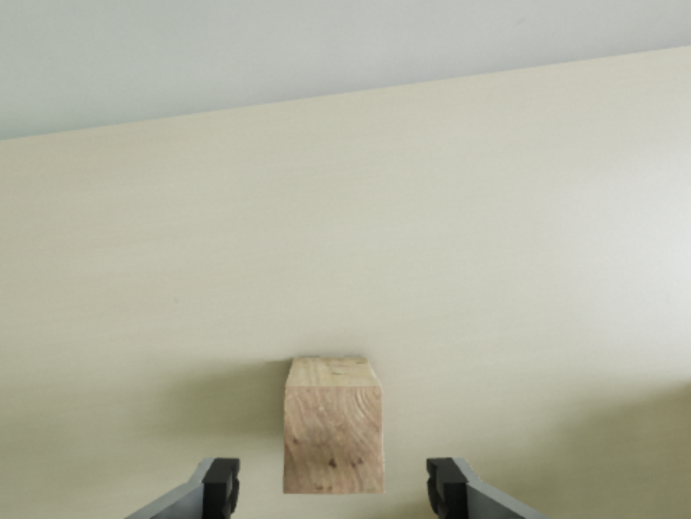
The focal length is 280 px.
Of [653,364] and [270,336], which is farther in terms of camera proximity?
[653,364]

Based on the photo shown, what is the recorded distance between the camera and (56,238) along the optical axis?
185 mm

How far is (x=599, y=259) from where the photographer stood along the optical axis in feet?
0.725

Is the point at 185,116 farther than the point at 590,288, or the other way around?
the point at 590,288

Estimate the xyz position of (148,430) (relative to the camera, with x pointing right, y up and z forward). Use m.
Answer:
(-0.131, -0.112, 0.187)

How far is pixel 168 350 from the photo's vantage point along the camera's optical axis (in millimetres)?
190

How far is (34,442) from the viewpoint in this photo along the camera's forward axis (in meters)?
0.180

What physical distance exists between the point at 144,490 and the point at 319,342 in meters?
0.145

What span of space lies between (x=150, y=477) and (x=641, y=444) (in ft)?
1.057

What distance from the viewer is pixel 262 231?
199mm

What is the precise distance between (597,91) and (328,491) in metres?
0.328

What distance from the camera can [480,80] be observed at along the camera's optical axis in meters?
0.220

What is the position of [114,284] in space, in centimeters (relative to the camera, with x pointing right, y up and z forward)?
(-16.4, -1.7, 18.8)

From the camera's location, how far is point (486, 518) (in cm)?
10.8

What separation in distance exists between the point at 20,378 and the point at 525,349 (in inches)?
13.54

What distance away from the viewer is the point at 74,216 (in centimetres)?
18.7

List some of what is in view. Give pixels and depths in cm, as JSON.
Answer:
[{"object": "medium small wooden cube", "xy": [314, 417], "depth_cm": 14.9}]
